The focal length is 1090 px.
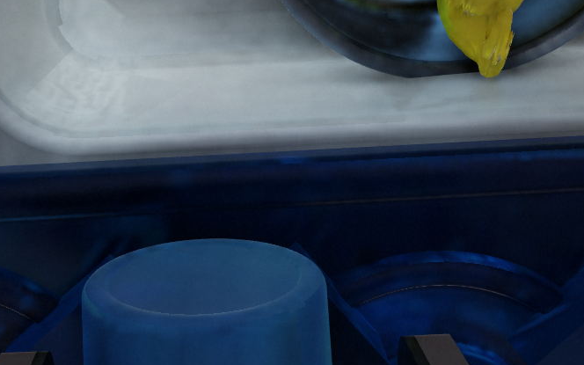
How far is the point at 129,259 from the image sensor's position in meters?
0.179

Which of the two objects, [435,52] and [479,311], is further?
[435,52]

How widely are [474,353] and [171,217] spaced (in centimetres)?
6.3

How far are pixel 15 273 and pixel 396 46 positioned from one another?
0.099 meters

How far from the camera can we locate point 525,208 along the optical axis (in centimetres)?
20.8

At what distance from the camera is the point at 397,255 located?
8.18 inches

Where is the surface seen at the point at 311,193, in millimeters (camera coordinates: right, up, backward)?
(4, -2, -201)

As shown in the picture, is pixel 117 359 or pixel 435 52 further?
pixel 435 52

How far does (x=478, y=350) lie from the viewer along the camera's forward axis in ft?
0.693

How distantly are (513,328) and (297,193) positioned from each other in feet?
0.165

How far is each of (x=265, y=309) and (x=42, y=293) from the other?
0.061 meters

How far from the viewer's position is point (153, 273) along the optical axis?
17.3 centimetres

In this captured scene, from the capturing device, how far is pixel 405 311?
209 mm

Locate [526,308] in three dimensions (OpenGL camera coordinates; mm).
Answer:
(45, -24, -211)

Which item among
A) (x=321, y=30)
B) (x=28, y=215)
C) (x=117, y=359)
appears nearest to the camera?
(x=117, y=359)

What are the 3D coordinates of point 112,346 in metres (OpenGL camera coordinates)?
(-0.026, -0.024, -0.158)

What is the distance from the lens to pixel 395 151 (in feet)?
0.671

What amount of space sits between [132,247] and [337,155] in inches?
1.66

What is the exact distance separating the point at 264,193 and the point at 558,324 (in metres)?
0.059

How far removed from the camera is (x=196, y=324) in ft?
0.503

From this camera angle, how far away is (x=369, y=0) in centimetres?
26.0

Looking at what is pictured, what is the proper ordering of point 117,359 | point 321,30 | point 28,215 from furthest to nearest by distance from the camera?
point 321,30, point 28,215, point 117,359

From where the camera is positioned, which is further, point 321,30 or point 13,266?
point 321,30
